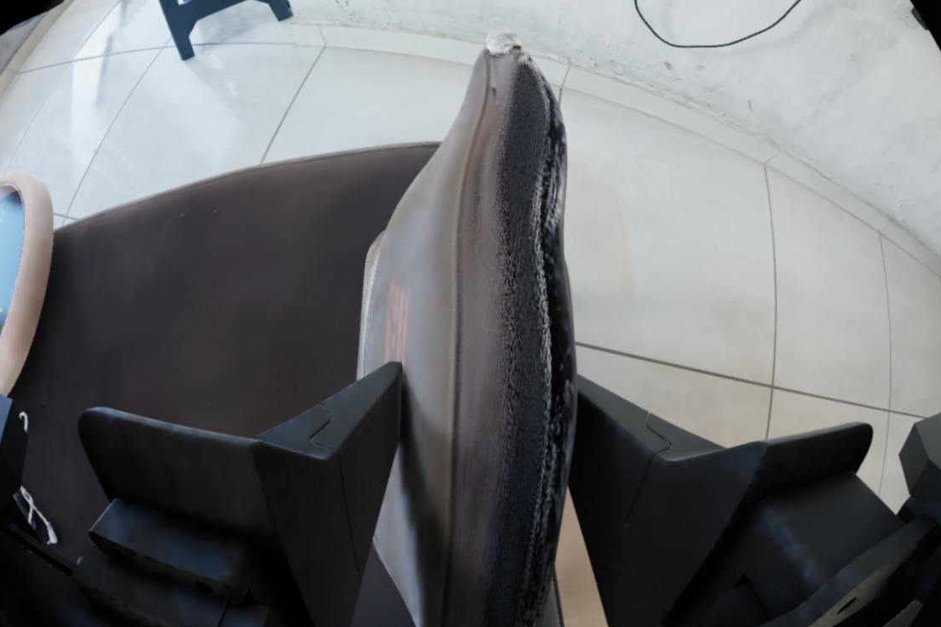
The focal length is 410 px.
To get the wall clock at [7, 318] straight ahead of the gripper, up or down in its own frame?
down
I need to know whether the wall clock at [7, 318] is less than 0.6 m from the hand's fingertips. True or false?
true
